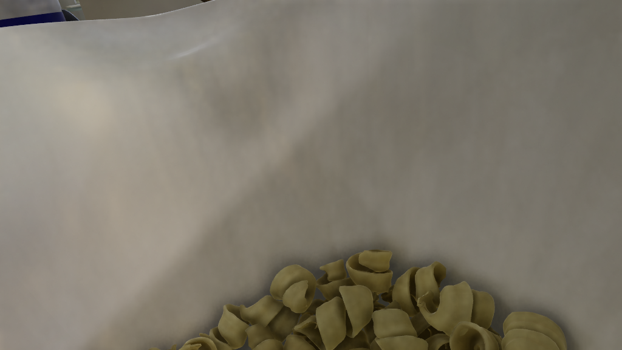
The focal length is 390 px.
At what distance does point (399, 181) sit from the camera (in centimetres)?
18.8

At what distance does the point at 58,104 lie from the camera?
162 millimetres

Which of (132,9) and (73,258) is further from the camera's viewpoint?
(132,9)

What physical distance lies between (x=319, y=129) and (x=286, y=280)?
0.076 meters

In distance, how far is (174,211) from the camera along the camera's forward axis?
0.618 feet

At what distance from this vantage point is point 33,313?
14.4cm

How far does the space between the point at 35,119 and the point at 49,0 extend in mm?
204

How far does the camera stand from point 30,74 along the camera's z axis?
0.512 ft

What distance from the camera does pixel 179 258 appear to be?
187mm

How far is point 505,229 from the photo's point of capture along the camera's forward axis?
160 mm

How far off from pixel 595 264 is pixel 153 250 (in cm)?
17.7

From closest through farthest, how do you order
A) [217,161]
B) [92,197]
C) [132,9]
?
[92,197] < [217,161] < [132,9]

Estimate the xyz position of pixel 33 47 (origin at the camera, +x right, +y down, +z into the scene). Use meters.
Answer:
(-0.113, -0.052, 0.158)

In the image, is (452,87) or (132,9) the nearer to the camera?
(452,87)

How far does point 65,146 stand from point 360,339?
151mm

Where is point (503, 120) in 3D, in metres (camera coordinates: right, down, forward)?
(0.078, -0.022, 0.157)

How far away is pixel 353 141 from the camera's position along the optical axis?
7.65 inches

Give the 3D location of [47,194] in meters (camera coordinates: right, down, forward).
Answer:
(-0.106, 0.008, 0.157)

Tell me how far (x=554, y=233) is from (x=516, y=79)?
6.0 centimetres

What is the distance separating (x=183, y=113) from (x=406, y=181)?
0.372 feet

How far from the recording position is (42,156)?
0.515ft

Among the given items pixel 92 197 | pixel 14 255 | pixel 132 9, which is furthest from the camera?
pixel 132 9

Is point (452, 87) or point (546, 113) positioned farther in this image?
point (452, 87)
